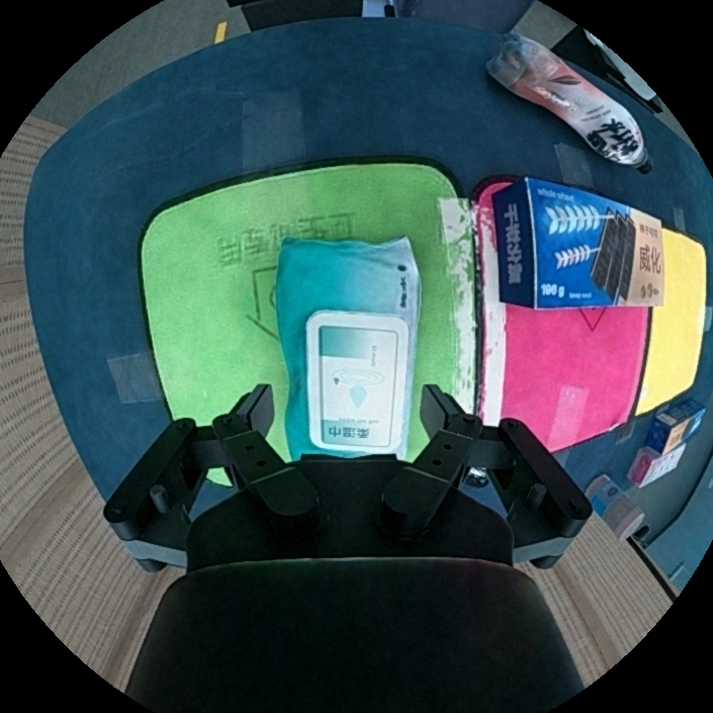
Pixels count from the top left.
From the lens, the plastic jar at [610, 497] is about twenty-five centimetres away.
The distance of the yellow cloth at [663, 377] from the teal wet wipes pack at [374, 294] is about forty-nine centimetres.
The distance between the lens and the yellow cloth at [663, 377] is twenty-five centimetres.
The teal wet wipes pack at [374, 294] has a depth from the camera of seventeen centimetres.
